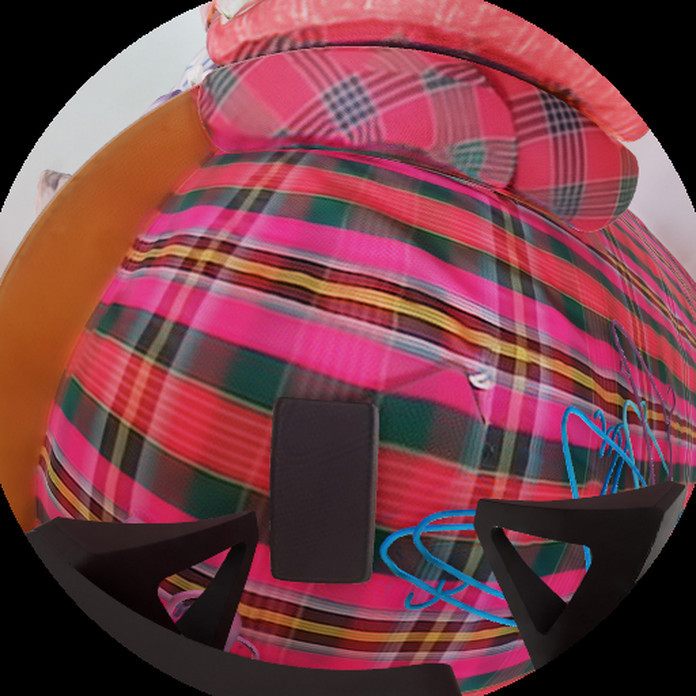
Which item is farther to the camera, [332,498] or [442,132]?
[442,132]

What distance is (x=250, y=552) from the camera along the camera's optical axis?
70 mm

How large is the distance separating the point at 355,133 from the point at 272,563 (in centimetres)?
44.8

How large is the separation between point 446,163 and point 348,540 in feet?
1.371

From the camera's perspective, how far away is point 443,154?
248mm

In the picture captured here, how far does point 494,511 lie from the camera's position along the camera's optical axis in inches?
2.71

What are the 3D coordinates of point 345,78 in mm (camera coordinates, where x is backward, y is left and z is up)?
(-176, 2, 306)

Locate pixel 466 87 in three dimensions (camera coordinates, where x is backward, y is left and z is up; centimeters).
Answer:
(-15.6, -13.2, 28.8)

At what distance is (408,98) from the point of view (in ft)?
0.614

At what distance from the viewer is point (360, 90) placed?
0.617 feet

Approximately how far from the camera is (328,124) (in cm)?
23.9

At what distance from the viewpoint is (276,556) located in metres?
0.137

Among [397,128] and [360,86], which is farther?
[397,128]

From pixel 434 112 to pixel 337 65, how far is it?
125mm

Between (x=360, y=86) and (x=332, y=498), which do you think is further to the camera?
(x=360, y=86)

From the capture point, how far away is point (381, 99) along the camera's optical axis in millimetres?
195

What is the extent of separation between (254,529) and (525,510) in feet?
0.314
